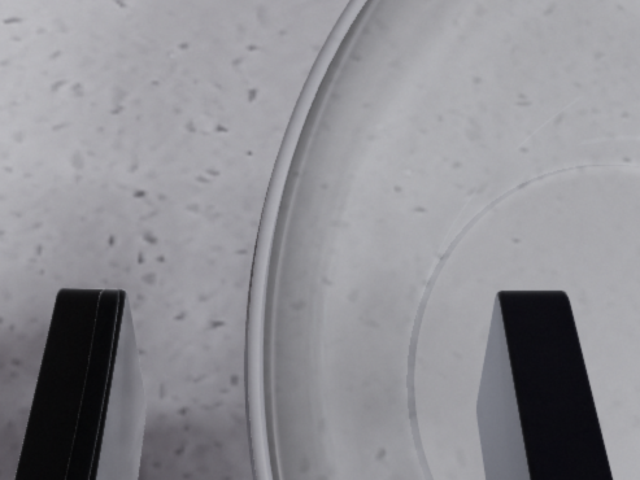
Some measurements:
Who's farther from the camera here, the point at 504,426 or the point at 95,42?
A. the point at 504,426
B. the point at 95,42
B
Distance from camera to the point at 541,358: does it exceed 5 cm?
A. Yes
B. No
A
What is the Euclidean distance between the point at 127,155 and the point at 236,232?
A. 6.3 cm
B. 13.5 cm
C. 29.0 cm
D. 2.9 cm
D
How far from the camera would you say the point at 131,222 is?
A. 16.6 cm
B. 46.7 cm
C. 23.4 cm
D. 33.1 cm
C
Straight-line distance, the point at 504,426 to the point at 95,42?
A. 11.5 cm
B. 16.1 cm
B
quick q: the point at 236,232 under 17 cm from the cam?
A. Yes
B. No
B
